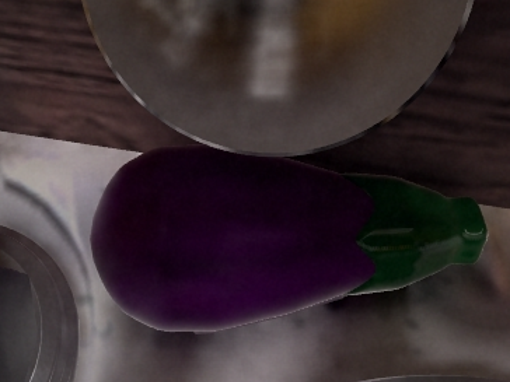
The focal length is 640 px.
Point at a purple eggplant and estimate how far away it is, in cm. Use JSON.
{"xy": [182, 223], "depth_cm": 9.8}
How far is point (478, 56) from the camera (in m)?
0.101
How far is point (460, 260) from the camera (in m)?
0.115
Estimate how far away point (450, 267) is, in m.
0.123
